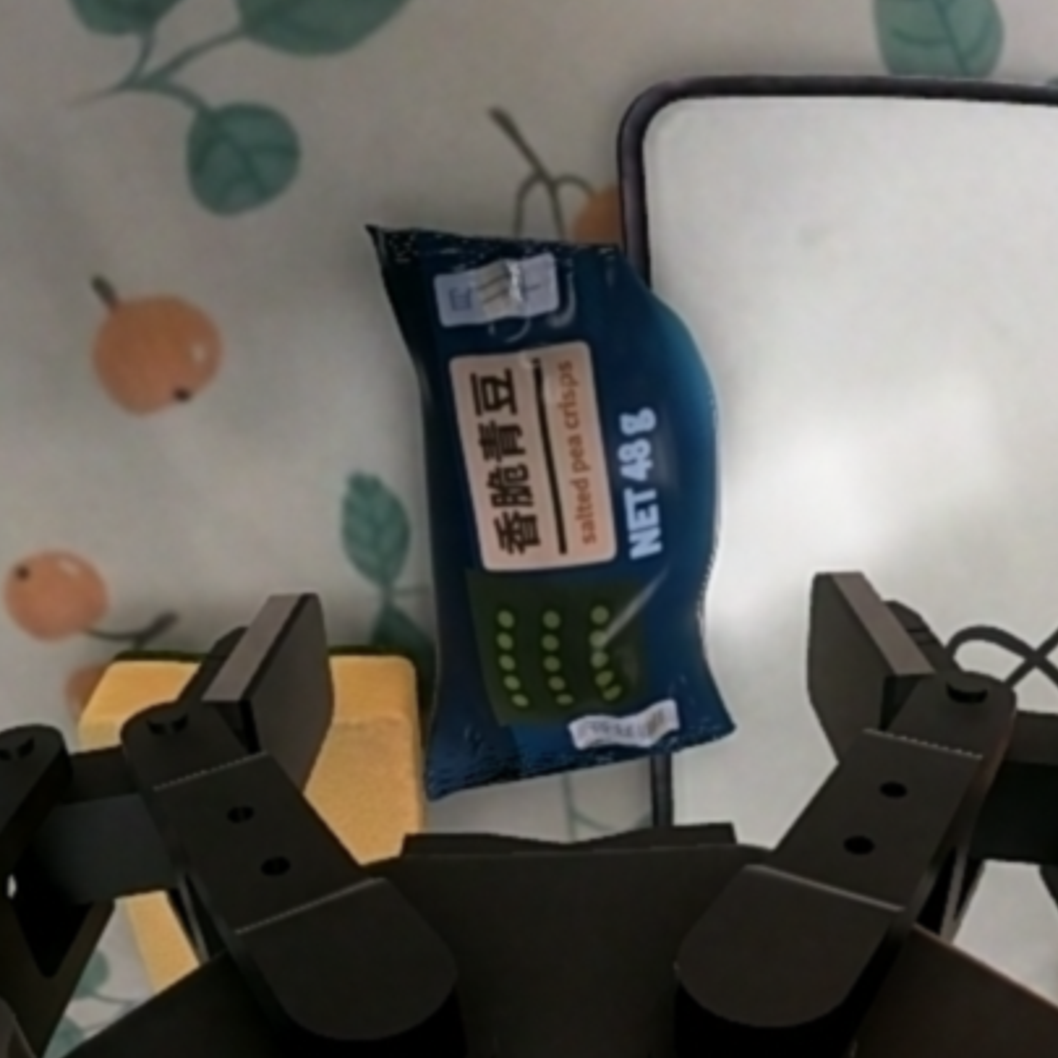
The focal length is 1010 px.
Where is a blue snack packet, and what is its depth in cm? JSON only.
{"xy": [612, 581], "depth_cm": 18.2}
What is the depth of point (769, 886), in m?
0.07
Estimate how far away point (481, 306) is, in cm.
16.9
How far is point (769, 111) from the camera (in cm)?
18.4
